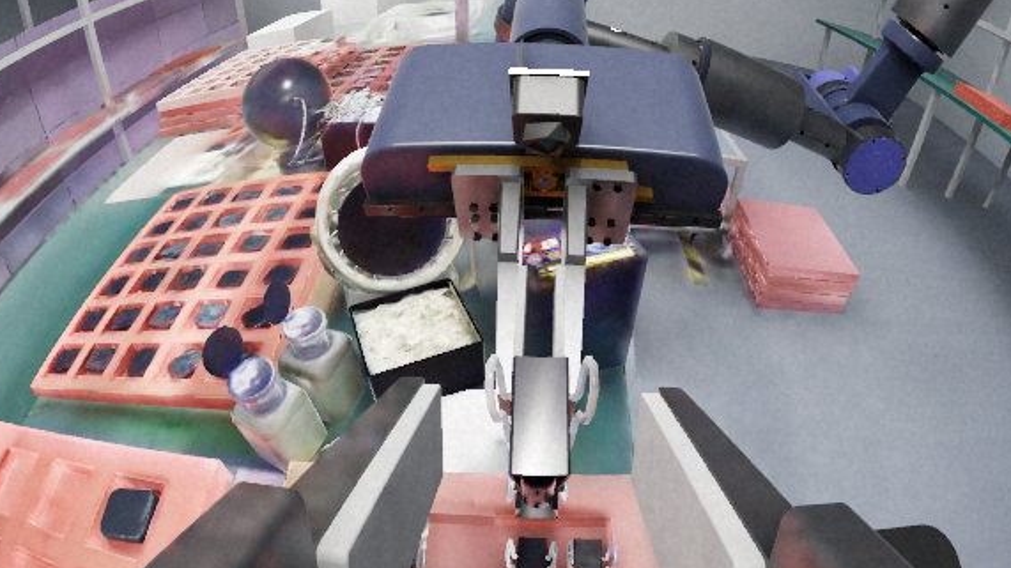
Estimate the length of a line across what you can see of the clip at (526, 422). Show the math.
Physical span ≈ 2.1 cm
Edge pixels: (494, 422), (587, 424)
Span in the image = √((587 - 494)² + (424 - 422)²) = 93 px
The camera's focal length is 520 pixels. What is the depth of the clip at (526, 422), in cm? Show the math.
Depth = focal length · physical span / span in the image = 520 · 2.1 / 93 = 11.7 cm
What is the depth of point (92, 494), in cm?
22.7
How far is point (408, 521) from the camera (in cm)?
6.3
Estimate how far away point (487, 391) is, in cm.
10.8
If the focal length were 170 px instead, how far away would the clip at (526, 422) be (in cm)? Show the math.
Depth = focal length · physical span / span in the image = 170 · 2.1 / 93 = 3.8 cm
